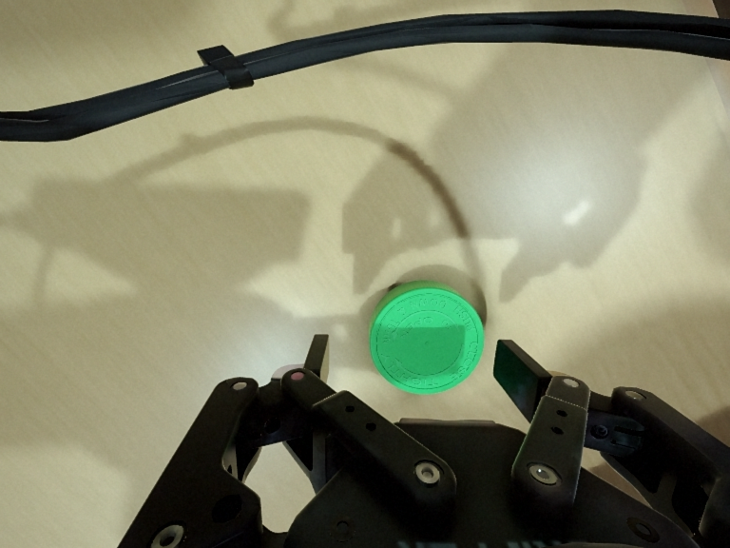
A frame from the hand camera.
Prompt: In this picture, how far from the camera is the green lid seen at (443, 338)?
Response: 17.9 centimeters

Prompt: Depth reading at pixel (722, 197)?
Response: 17.9 centimeters

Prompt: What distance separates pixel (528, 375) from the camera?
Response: 12.3 centimeters

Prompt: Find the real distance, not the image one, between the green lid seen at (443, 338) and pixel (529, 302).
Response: 6.5 centimeters

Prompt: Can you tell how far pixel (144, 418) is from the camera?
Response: 21.4 centimeters

